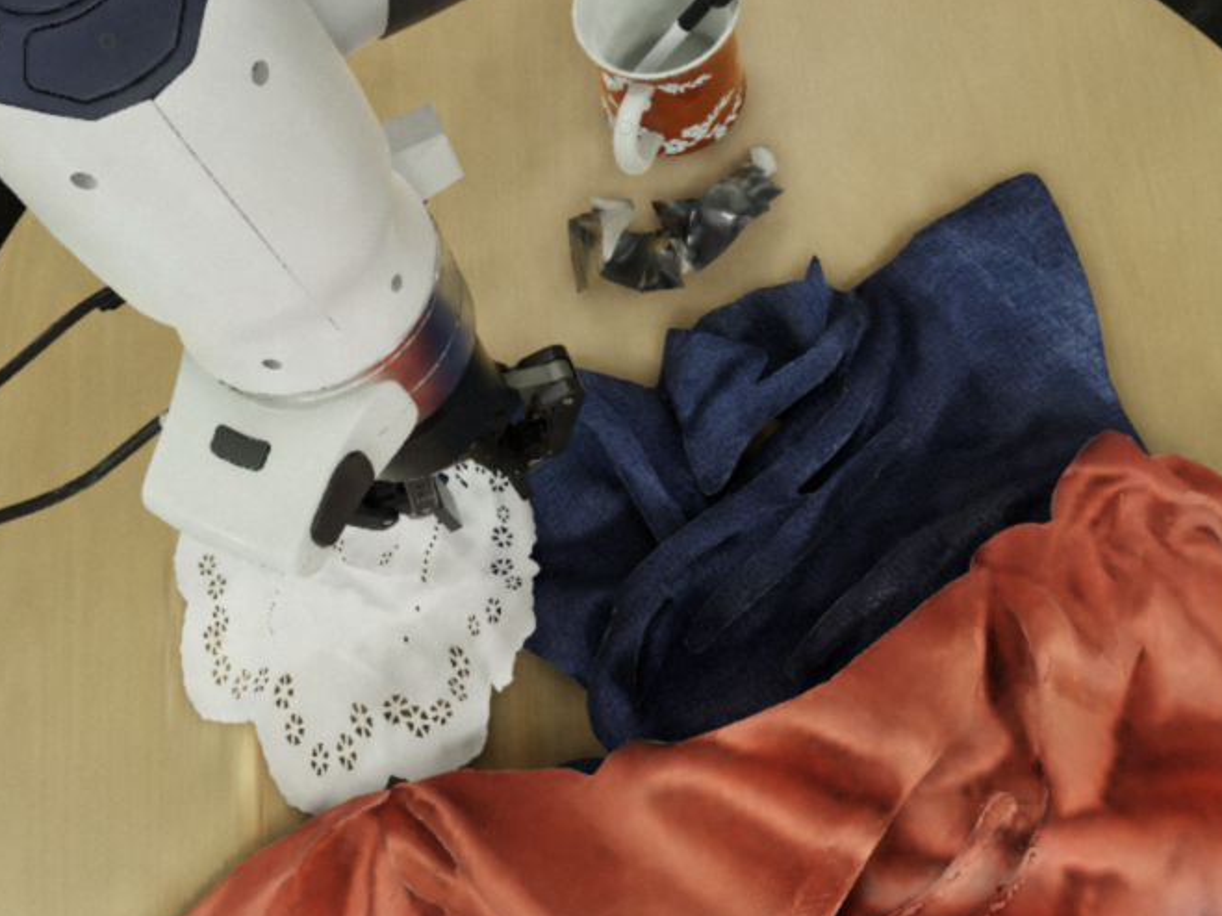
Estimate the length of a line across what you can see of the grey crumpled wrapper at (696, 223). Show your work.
Physical size ~ 12.0 cm
Edge pixels: (571, 262), (773, 199)
Size in the image = sqrt((773 - 571)**2 + (262 - 199)**2) = 212 px
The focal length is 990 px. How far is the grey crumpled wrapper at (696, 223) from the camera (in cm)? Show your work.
Depth = focal length * physical size / size in the image = 990 * 12.0 / 212 = 56.0 cm
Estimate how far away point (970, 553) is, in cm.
46.6
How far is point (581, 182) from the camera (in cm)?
61.7
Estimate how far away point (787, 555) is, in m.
0.478
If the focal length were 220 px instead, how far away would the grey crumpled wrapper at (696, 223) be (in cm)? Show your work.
Depth = focal length * physical size / size in the image = 220 * 12.0 / 212 = 12.5 cm
